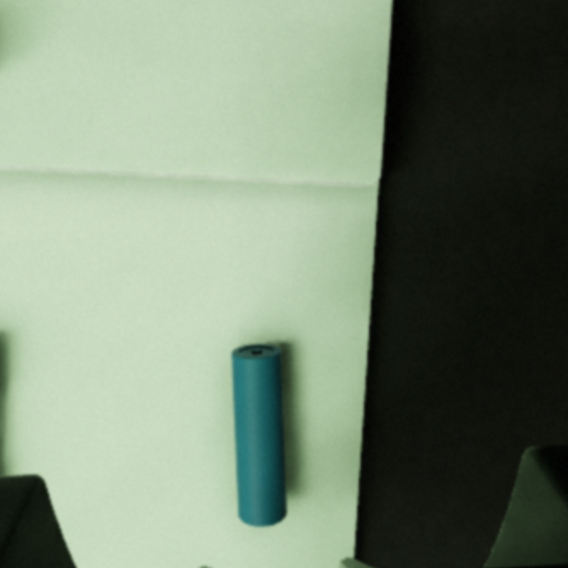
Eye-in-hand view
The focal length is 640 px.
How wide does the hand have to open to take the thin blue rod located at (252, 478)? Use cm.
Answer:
1.4 cm.
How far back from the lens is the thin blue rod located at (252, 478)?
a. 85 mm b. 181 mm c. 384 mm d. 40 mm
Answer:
b
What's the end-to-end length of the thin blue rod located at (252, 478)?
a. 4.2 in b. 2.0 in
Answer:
b
